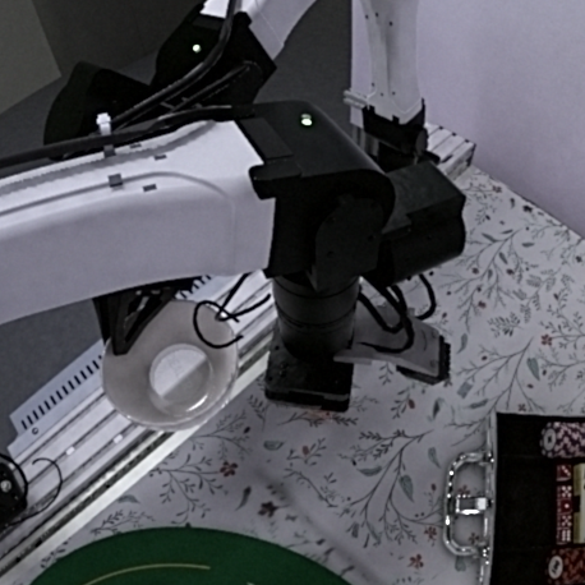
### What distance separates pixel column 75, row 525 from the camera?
Around 0.414 meters.

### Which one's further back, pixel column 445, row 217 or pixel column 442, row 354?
Pixel column 442, row 354.

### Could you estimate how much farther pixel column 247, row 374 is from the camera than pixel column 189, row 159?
Around 0.360 meters.

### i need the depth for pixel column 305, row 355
Around 0.316 meters.

